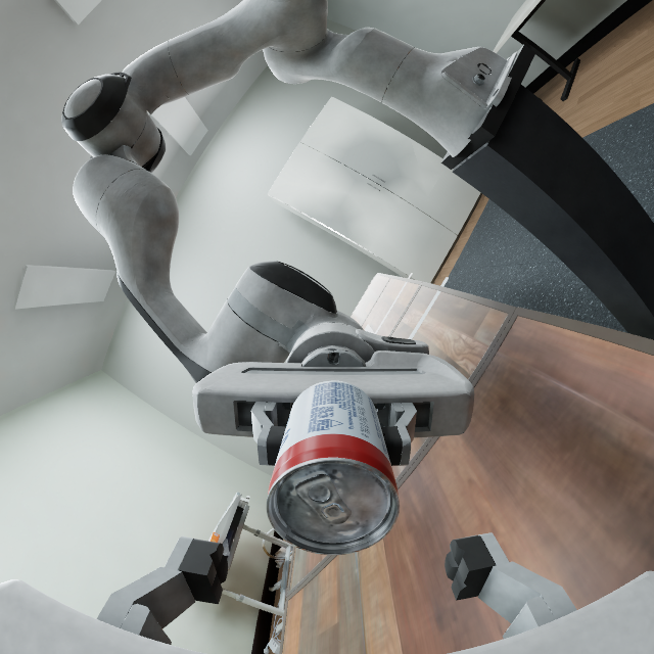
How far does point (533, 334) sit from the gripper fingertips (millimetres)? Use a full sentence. Measured at the fingertips, my distance to point (533, 334) is 303 millimetres.
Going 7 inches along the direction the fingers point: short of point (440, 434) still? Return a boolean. False
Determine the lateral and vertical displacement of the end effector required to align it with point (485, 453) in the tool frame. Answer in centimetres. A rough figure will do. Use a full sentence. To center point (485, 453) on the tool axis, the gripper moves 15 centimetres to the right and 7 centimetres down.
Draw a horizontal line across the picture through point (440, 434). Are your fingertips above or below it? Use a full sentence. In the picture, the fingertips are below point (440, 434).
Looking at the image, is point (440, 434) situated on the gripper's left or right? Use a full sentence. Relative to the end effector, point (440, 434) falls on the right.
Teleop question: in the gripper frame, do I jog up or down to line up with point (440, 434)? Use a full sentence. In the gripper's own frame, the vertical direction toward point (440, 434) is down.
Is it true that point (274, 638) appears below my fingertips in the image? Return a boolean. True.
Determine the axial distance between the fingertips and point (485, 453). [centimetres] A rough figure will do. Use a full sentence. The axial distance from the jaws to point (485, 453) is 17 centimetres.
